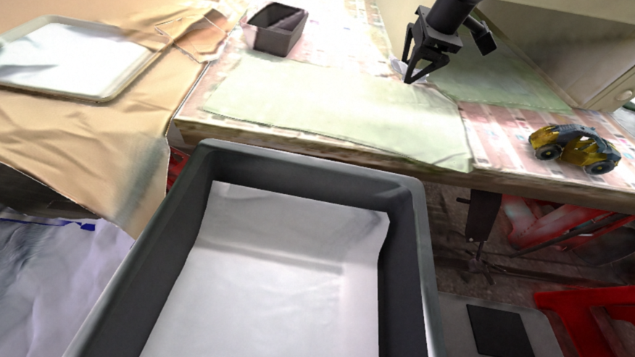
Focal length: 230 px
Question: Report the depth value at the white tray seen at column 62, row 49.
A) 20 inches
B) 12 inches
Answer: A

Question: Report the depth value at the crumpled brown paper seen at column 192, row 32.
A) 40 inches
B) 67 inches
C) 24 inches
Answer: C

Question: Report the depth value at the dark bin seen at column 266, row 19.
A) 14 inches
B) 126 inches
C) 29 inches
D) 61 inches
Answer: C

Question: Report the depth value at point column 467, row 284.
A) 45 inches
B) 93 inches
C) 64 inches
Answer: A

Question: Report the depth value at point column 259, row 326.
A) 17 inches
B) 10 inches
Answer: B

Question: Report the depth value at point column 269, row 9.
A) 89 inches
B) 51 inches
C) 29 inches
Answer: C

